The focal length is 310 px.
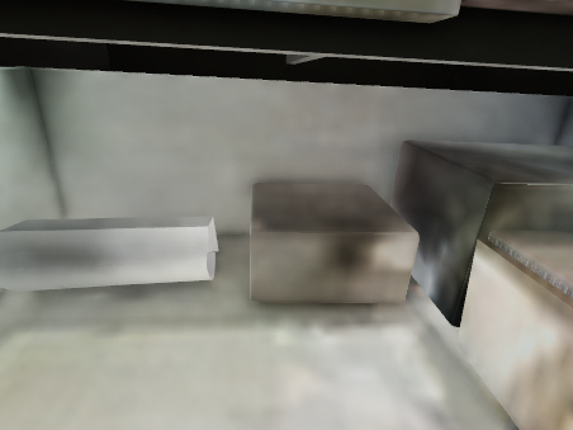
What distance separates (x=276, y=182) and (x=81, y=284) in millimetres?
231

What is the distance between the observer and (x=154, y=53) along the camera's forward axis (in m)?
0.606

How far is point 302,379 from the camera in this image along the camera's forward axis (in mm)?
228

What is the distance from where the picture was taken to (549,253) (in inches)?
7.42

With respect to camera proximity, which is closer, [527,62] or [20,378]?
[527,62]

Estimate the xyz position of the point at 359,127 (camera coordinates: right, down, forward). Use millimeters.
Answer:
(89, -108, 376)

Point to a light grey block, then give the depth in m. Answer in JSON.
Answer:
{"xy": [70, 247], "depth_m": 0.268}

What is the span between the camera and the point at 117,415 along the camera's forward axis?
19.9 cm

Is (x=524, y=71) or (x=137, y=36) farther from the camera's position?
(x=524, y=71)

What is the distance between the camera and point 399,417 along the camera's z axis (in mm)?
207

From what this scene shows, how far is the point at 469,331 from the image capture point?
237 millimetres

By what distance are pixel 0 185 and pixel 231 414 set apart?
0.291 meters

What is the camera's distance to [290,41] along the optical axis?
125 mm

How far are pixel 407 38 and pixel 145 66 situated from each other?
632 mm

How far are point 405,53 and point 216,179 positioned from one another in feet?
0.957

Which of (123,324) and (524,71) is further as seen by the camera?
(524,71)

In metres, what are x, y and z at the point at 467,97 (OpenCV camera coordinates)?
(0.220, -0.144, 0.372)

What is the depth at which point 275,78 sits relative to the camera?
2.119 feet
